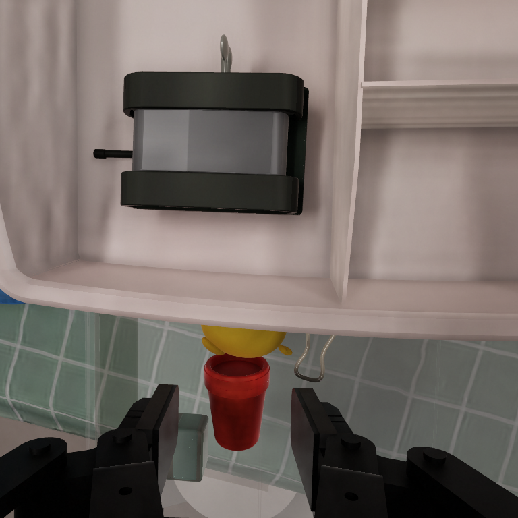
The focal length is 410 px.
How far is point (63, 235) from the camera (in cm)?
12.4
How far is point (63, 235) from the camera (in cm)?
12.4
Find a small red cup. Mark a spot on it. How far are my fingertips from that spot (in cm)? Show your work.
Where the fingertips would meet: pixel (234, 418), depth ≈ 14.5 cm
Small red cup: pixel (226, 380), depth ≈ 15.7 cm
Ahead = object depth − fingertip depth = 15.7 − 14.5 = 1.2 cm
Right of the fingertips ≈ -0.3 cm
Down from the fingertips ≈ -1.0 cm
Distance = √(ahead² + right² + down²) = √(1.2² + (-0.3)² + (-1.0)²) = 1.6 cm
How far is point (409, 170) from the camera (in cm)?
12.1
